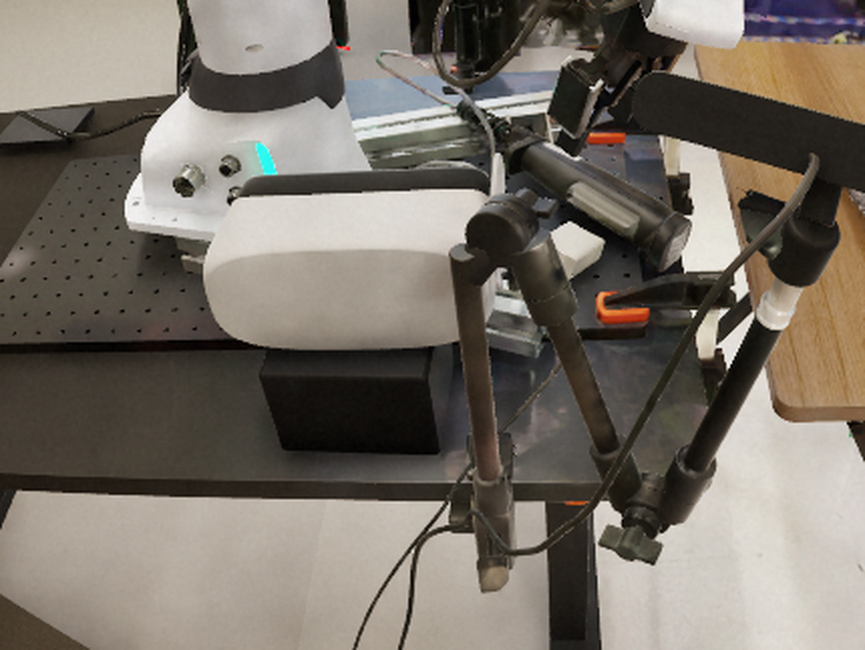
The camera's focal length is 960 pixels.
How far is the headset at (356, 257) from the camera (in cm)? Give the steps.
True span ≈ 11.8 cm
Edges: (349, 171), (365, 349)
Apparent span = √((365 - 349)² + (349 - 171)²) = 179 px
Distance = focal length × true span / apparent span = 960 × 11.8 / 179 = 63.3 cm
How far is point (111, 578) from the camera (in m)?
1.40
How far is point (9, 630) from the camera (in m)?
1.31
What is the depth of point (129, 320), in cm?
76.6
